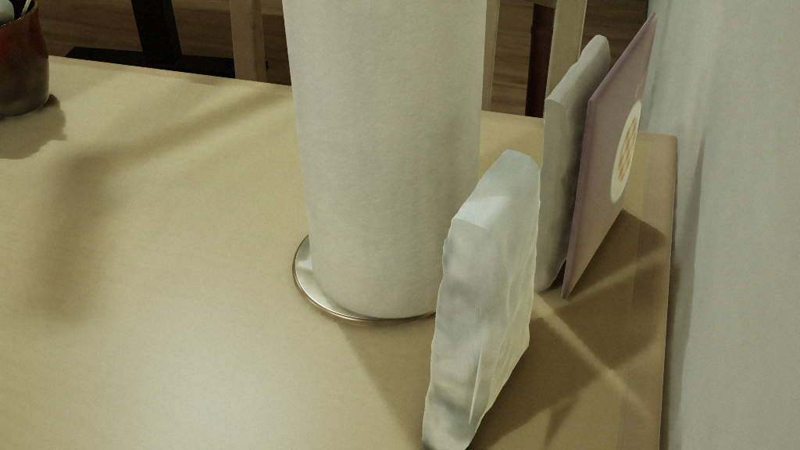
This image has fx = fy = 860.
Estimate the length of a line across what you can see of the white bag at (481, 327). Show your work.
True size ≈ 20.1 cm
Endpoints: (467, 446), (503, 152)
Apparent size = √((503 - 467)² + (446 - 152)²) = 296 px
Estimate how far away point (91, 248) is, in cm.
77.9
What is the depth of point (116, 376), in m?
0.66
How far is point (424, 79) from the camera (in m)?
0.56
